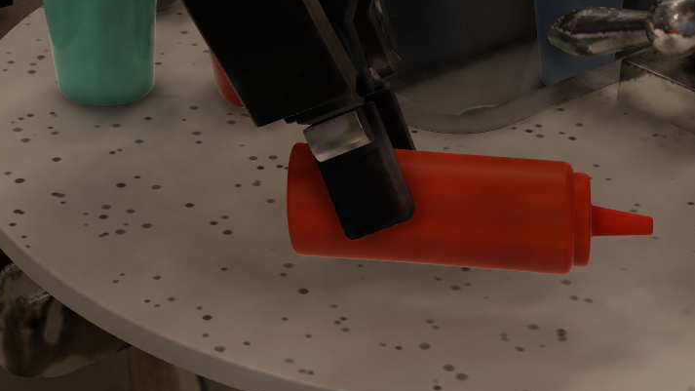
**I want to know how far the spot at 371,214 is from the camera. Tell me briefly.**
Somewhere near 478 millimetres.

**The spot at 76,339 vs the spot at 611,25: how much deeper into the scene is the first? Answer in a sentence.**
The spot at 76,339 is farther by 151 millimetres.

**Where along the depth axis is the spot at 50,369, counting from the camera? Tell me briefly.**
Maybe 772 millimetres.

